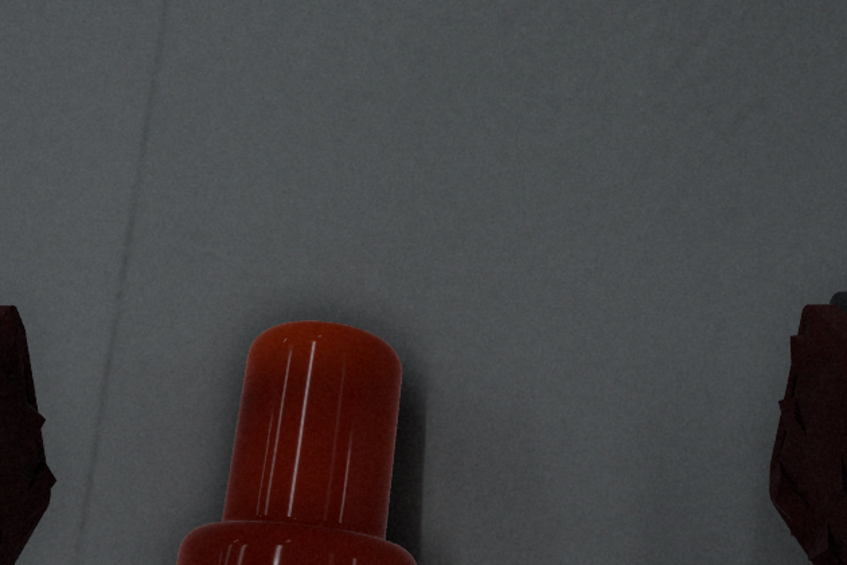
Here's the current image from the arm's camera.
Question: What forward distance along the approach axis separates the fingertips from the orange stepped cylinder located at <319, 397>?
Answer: 0.025 metres

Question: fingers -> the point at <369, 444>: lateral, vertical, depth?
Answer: 0.004 metres left, 0.017 metres down, 0.024 metres forward

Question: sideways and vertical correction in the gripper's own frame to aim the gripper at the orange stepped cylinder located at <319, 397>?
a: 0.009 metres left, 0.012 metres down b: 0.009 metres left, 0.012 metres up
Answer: a: 0.009 metres left, 0.012 metres down

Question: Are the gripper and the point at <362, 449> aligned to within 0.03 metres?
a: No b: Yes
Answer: b: Yes

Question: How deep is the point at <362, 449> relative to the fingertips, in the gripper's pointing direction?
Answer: 0.023 metres

